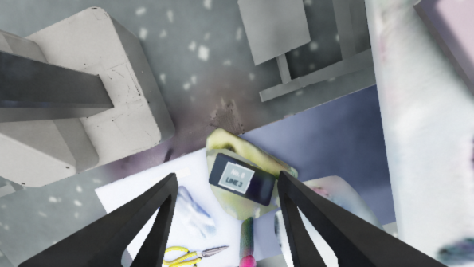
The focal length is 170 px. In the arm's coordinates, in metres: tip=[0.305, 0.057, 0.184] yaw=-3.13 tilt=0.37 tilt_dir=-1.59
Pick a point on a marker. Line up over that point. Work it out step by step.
Marker: pixel (247, 240)
Spot straight below the gripper: (226, 131)
Gap right in the picture ≈ 0.052 m
Gap up in the picture ≈ -0.271 m
Picture right, in the arm's axes = (cos(yaw), sin(yaw)) = (cos(-3.13), sin(-3.13)) = (-1.000, -0.012)
Picture up, in the arm's axes = (-sin(yaw), cos(yaw)) = (0.012, -1.000)
Move = gap right · picture right + gap up · picture up = 0.052 · (-1.000, -0.012) + (-0.271) · (0.012, -1.000) = (-0.055, 0.270) m
New position = tip + move = (0.305, 0.057) + (-0.055, 0.270) = (0.250, 0.327) m
Distance to move = √((-0.055)² + 0.270²) = 0.276 m
Already lined up (within 0.02 m)? 0.276 ≥ 0.02, so no
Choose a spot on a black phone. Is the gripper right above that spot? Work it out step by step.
Black phone: pixel (227, 170)
Spot straight below the gripper: (226, 131)
Gap right in the picture ≈ 0.002 m
Gap up in the picture ≈ -0.089 m
Picture right, in the arm's axes = (cos(yaw), sin(yaw)) = (cos(-3.13), sin(-3.13)) = (-1.000, -0.012)
Picture up, in the arm's axes = (-sin(yaw), cos(yaw)) = (0.012, -1.000)
Move = gap right · picture right + gap up · picture up = 0.002 · (-1.000, -0.012) + (-0.089) · (0.012, -1.000) = (-0.003, 0.089) m
New position = tip + move = (0.305, 0.057) + (-0.003, 0.089) = (0.302, 0.146) m
Distance to move = √((-0.003)² + 0.089²) = 0.089 m
Lined up (within 0.02 m)? 0.089 ≥ 0.02, so no
